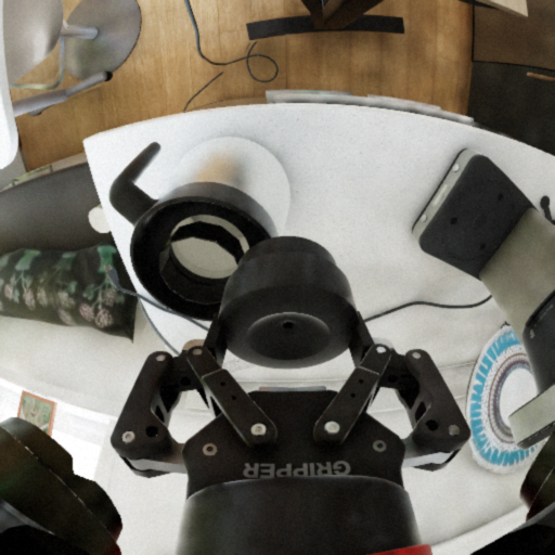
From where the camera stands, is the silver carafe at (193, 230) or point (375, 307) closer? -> silver carafe at (193, 230)
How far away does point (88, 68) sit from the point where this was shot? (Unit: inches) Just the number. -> 31.1
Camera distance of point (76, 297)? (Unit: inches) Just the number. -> 29.2
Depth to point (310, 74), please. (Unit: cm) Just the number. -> 91.7
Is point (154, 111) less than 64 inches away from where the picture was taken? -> Yes.
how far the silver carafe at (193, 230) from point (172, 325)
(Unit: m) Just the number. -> 0.407
